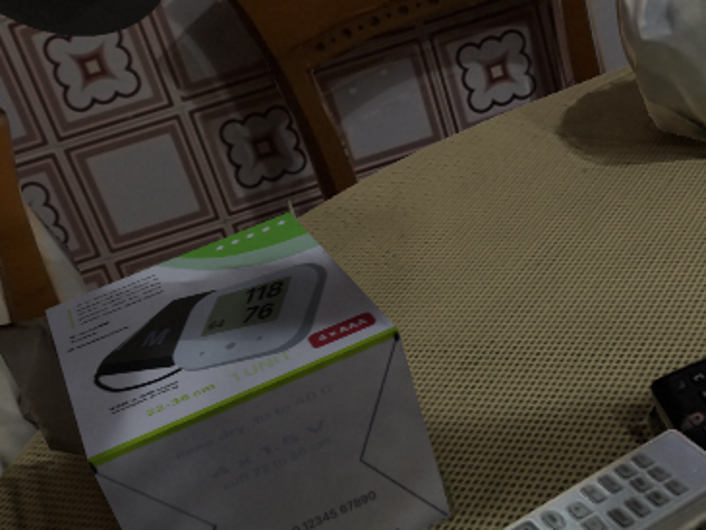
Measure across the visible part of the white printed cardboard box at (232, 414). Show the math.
Physical span ≈ 12.9 cm
Opposite edges: (97, 481), (399, 333)
Apparent span = √((399 − 97)² + (481 − 333)²) = 336 px
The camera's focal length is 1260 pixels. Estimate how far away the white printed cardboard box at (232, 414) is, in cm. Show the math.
Depth = focal length × physical span / apparent span = 1260 × 12.9 / 336 = 48.4 cm
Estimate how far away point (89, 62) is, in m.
1.458
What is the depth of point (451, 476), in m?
0.578
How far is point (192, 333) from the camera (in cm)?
54.8
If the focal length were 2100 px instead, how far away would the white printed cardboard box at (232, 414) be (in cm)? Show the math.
Depth = focal length × physical span / apparent span = 2100 × 12.9 / 336 = 80.6 cm
